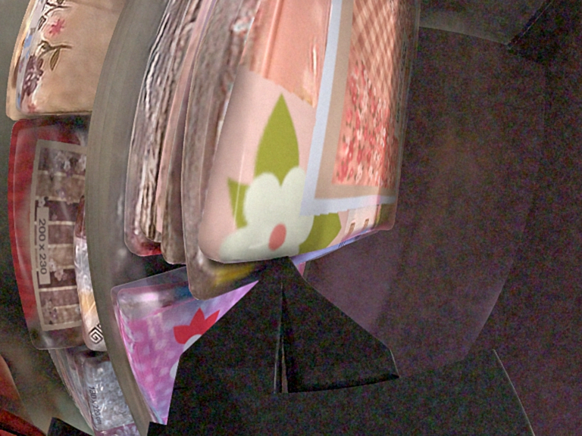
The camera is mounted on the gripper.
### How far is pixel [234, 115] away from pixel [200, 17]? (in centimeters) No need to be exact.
9 cm

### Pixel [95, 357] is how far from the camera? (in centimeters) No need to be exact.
28 cm

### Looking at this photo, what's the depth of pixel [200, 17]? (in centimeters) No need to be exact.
10 cm

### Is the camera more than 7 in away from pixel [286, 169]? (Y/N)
N

